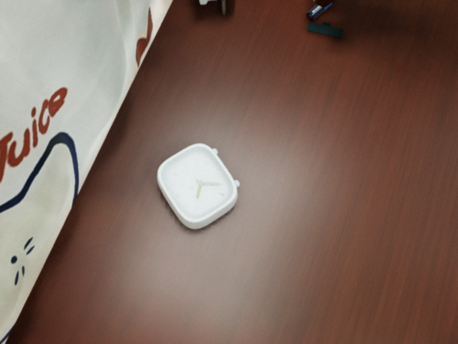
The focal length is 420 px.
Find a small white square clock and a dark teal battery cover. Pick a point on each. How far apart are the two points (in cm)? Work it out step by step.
Small white square clock: pixel (200, 203), depth: about 51.6 cm
Dark teal battery cover: pixel (326, 27), depth: about 63.1 cm
Difference in the image plane: about 31.0 cm
Depth difference = 63.1 - 51.6 = 11.5 cm
Straight-line distance = sqrt(difference in the image plane^2 + depth difference^2) = sqrt(31.0^2 + 11.5^2) = 33.1 cm
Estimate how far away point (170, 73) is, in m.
0.599
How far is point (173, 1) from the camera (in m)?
0.634
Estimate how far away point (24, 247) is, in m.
0.420
